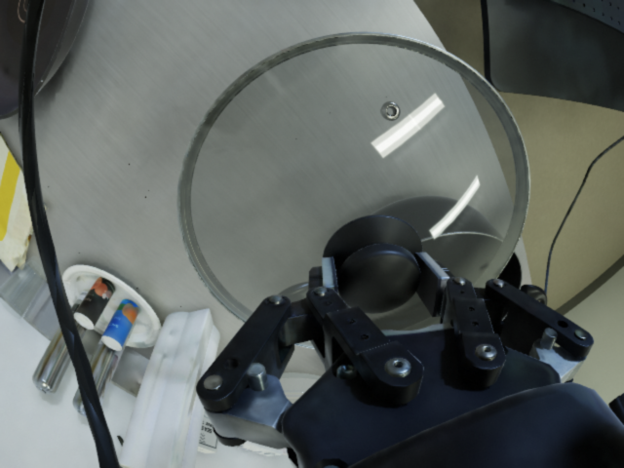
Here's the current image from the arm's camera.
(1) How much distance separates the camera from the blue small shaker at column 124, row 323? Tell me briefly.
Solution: 40.9 cm.
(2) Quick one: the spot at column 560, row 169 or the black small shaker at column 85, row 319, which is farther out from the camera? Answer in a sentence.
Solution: The spot at column 560, row 169 is farther.
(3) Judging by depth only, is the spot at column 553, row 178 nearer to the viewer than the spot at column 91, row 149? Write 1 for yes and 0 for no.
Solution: 0
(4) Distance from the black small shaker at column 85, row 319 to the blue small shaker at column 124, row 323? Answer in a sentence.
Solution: That's roughly 7.2 cm.
